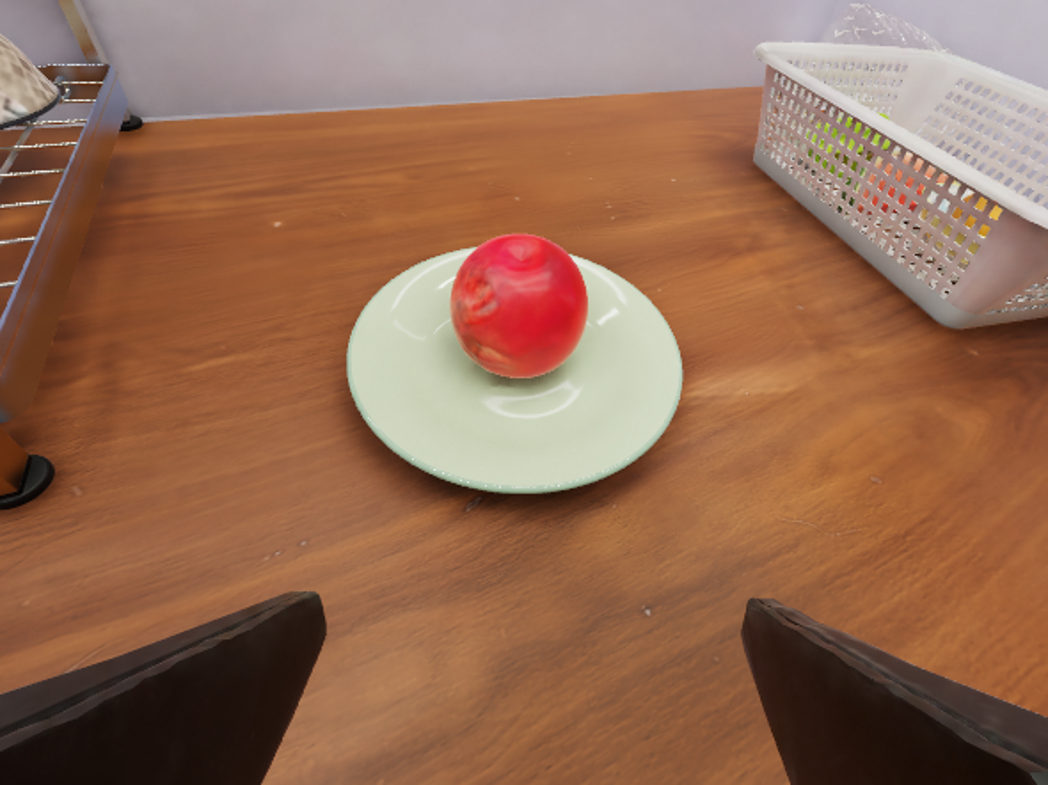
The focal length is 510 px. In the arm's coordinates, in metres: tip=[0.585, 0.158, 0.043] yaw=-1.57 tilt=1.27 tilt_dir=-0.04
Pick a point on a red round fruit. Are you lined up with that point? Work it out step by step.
Red round fruit: pixel (526, 306)
Where the gripper would land if it went straight down: (502, 713)
Gap right in the picture ≈ -0.001 m
Gap up in the picture ≈ 0.147 m
Picture right, in the arm's axes = (cos(yaw), sin(yaw)) = (cos(-1.57), sin(-1.57)) = (0.001, -1.000)
Picture up, in the arm's axes = (-sin(yaw), cos(yaw)) = (1.000, 0.001)
Move = gap right × picture right + gap up × picture up = -0.001 × (0.001, -1.000) + 0.147 × (1.000, 0.001) = (0.147, 0.001) m
Goal = tip + move = (0.585, 0.158) + (0.147, 0.001) = (0.732, 0.159) m
Length of the move = √(0.147² + 0.001²) = 0.147 m
Lined up (within 0.02 m)? 0.147 ≥ 0.02, so no
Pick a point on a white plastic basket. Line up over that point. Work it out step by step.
White plastic basket: pixel (1043, 237)
Where the gripper would land if it went straight down: (502, 713)
Gap right in the picture ≈ 0.301 m
Gap up in the picture ≈ 0.215 m
Picture right, in the arm's axes = (cos(yaw), sin(yaw)) = (cos(-1.57), sin(-1.57)) = (0.001, -1.000)
Picture up, in the arm's axes = (-sin(yaw), cos(yaw)) = (1.000, 0.001)
Move = gap right × picture right + gap up × picture up = 0.301 × (0.001, -1.000) + 0.215 × (1.000, 0.001) = (0.215, -0.301) m
Goal = tip + move = (0.585, 0.158) + (0.215, -0.301) = (0.800, -0.143) m
Length of the move = √(0.215² + (-0.301)²) = 0.370 m
Lined up to begin with (within 0.02 m)? 0.370 ≥ 0.02, so no
